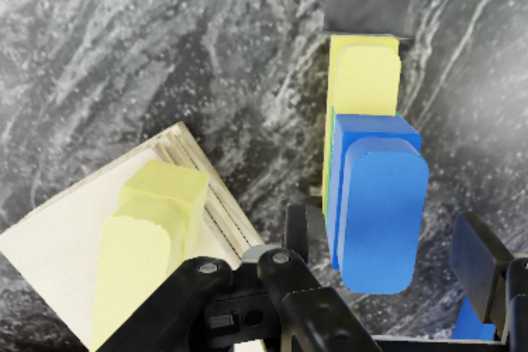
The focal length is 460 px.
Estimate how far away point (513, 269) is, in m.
0.12
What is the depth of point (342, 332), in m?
0.09
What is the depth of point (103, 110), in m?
0.28
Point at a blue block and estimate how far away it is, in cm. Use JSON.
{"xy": [366, 228], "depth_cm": 17.8}
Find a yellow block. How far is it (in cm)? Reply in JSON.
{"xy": [359, 83], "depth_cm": 21.2}
